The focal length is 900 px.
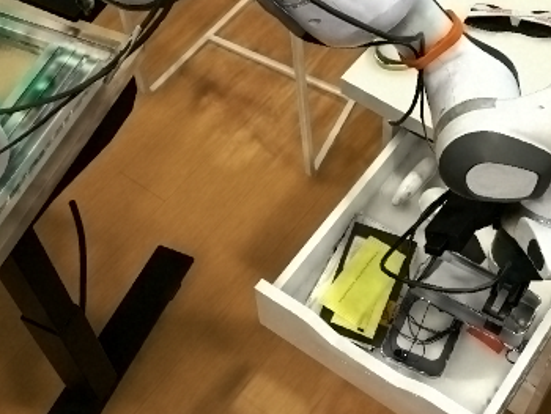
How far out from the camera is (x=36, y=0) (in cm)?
132.9

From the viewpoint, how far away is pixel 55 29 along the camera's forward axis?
1255 millimetres

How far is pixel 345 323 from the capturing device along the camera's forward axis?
3.836 ft

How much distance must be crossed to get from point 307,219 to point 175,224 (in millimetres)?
292

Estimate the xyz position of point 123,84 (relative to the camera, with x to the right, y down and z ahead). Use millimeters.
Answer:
(-212, -172, 1270)

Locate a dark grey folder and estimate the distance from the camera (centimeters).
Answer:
(323,314), 118.6 centimeters

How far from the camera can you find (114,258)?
1.966 metres

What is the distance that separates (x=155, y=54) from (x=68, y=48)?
105.6cm

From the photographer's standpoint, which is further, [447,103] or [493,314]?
[493,314]

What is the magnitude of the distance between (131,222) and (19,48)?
772mm

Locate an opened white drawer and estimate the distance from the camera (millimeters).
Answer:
(435, 411), 1046 millimeters

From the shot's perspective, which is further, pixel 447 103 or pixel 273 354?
pixel 273 354

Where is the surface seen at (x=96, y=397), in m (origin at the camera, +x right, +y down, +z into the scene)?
(-0.323, 0.345, 1.658)

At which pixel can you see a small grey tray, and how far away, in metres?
(432, 296), 1.126 metres

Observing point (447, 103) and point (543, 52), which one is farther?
point (543, 52)

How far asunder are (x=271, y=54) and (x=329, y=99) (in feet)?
0.682

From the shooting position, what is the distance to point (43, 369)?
72.37 inches

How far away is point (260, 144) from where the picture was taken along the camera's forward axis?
2.110 meters

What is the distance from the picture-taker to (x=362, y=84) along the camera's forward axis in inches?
48.14

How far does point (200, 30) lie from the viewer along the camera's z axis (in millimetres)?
2313
